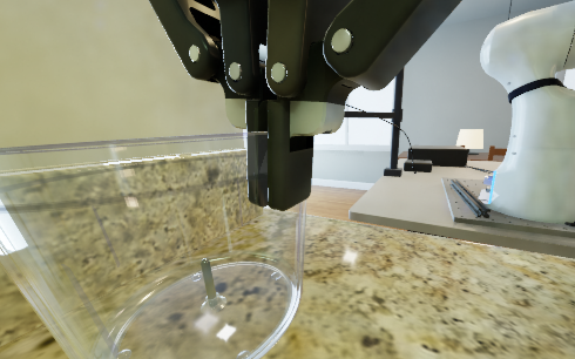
### Give the depth of the clear round container at (191, 299) relative to the camera.
~7.6 cm

### Give the depth of point (403, 36) relative to the camera.
~4.9 cm

### Give the depth of point (305, 106) relative to the camera.
~6.7 cm

